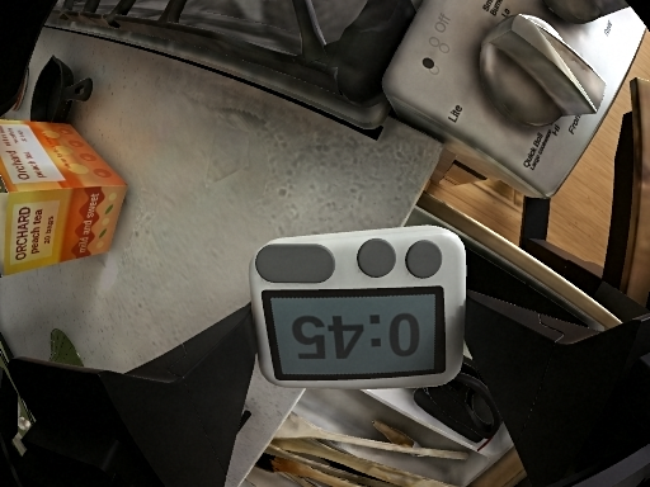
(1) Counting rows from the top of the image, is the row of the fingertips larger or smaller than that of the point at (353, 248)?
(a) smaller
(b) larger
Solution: (b) larger
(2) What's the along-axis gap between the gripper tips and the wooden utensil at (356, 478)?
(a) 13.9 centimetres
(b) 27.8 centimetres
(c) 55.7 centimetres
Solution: (a) 13.9 centimetres
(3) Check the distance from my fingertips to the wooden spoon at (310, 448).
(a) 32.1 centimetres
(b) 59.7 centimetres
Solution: (a) 32.1 centimetres
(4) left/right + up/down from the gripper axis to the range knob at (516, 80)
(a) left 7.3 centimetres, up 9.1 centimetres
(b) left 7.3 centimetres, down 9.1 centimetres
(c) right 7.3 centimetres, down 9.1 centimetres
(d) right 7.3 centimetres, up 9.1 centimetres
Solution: (d) right 7.3 centimetres, up 9.1 centimetres
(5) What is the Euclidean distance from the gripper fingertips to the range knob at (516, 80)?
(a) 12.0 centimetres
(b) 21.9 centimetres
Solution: (a) 12.0 centimetres
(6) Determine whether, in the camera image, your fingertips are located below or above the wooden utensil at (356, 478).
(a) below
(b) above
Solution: (b) above
